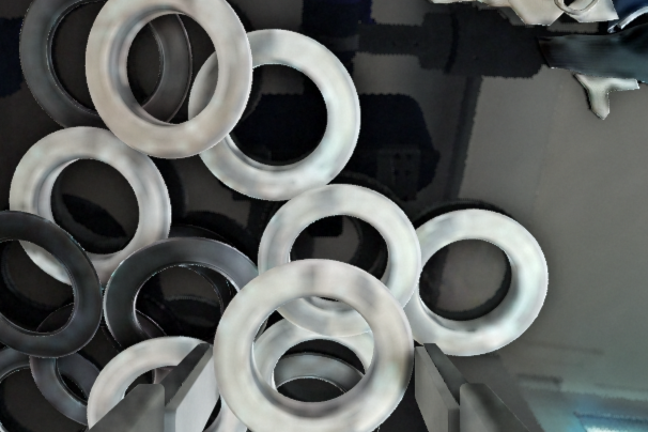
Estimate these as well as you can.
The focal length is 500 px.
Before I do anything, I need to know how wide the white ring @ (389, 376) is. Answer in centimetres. 6.5
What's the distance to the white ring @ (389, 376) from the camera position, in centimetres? 16.5
